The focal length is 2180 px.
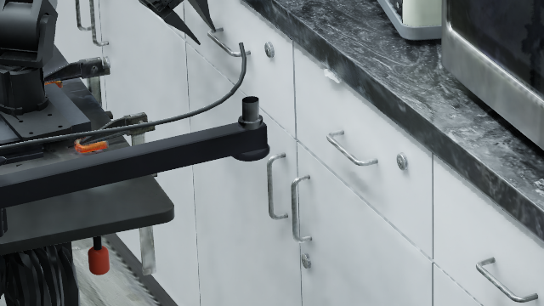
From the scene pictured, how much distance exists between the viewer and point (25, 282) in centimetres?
276.8

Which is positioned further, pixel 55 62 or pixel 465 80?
pixel 55 62

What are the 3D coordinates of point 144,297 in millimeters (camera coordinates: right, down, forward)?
(-239, 271, 4096)

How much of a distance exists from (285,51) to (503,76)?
21.86 inches

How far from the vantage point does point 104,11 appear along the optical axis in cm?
387.3

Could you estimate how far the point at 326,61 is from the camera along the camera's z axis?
299.5 cm

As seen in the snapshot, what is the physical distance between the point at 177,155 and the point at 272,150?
113.2 cm

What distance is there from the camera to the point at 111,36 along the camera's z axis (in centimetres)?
386.4

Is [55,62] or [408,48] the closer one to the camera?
[408,48]

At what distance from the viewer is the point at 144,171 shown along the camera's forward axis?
7.024 ft

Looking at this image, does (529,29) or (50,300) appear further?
(50,300)

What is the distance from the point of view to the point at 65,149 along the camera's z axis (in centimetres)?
285.1

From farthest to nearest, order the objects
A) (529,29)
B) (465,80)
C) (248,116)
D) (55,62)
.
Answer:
(55,62), (465,80), (529,29), (248,116)

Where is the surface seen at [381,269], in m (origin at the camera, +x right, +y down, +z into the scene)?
(0.151, 0.161, 3.001)

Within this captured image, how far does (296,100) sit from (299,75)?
48 mm

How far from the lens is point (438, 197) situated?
2785mm

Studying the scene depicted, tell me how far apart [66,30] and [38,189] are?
2.023 metres

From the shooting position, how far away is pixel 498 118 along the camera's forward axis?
2.743 metres

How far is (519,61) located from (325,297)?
2.316 ft

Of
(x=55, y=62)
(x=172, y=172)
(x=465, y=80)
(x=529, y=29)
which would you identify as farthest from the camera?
(x=172, y=172)

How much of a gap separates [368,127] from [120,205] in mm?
394

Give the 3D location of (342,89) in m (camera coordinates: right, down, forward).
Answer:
(0.097, -0.087, 2.987)

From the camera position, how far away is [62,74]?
3028mm
